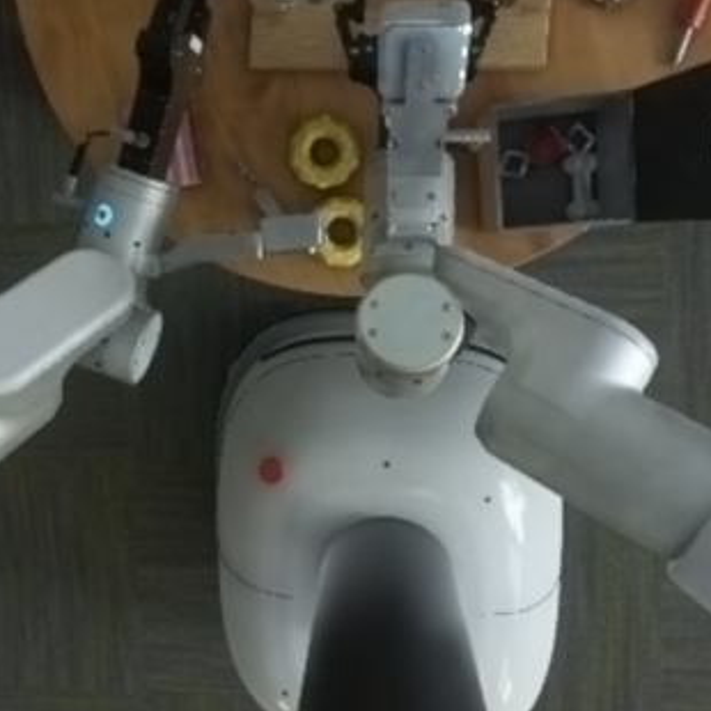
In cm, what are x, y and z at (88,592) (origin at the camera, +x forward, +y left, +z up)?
(149.5, 58.2, -49.8)

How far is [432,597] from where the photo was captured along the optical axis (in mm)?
777

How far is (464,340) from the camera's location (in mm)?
444

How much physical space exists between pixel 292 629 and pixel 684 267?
90.6cm

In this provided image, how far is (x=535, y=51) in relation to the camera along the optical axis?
1.836ft

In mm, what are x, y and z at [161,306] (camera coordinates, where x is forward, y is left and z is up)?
(1383, 398, 100)

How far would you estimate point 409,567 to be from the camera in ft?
2.698

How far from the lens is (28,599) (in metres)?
1.501

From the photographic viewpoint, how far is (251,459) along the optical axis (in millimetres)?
1007

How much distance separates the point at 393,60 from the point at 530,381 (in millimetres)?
178

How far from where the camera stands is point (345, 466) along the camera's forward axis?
96.0 cm

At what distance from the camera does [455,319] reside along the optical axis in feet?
1.344
